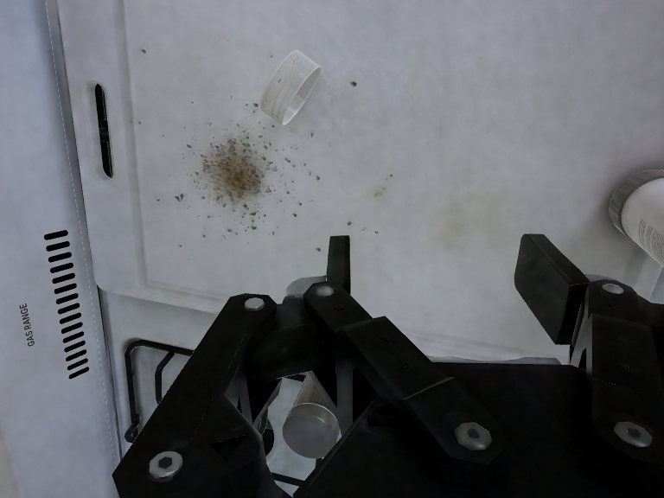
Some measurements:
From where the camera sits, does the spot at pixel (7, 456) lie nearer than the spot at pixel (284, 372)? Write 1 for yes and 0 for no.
0

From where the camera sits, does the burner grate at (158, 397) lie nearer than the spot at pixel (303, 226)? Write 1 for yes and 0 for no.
0

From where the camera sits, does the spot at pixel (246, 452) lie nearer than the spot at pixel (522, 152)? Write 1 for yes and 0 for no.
1

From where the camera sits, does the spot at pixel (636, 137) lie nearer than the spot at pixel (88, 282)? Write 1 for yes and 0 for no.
1

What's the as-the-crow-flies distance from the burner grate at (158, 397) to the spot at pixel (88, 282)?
13.6 centimeters

